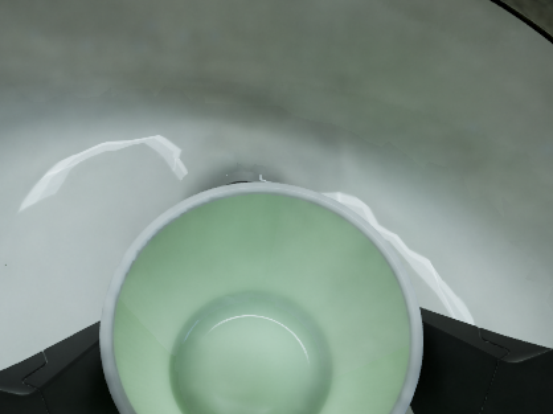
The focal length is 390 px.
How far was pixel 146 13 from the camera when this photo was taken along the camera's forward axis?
6.68 inches

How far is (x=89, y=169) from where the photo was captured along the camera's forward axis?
0.195 m

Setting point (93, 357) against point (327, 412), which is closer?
point (93, 357)

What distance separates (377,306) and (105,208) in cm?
15.0

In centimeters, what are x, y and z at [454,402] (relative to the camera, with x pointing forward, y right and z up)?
(7.2, 4.1, -4.2)

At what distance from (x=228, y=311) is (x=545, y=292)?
0.153m

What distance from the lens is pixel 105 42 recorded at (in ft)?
0.588

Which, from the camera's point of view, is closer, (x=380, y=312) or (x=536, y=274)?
(x=380, y=312)

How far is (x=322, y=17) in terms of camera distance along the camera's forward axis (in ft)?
0.539

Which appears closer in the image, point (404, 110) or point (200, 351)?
point (200, 351)

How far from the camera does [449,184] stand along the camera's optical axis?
7.46 inches

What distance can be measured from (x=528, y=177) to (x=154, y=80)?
200mm

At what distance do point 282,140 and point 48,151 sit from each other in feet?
0.434

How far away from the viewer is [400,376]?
8.2 centimetres

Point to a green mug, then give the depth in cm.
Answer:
[240, 386], 14.5 cm

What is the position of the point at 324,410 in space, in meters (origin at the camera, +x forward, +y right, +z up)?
(0.130, 0.019, -0.075)

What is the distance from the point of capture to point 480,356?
0.066 meters

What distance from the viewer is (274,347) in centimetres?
15.6
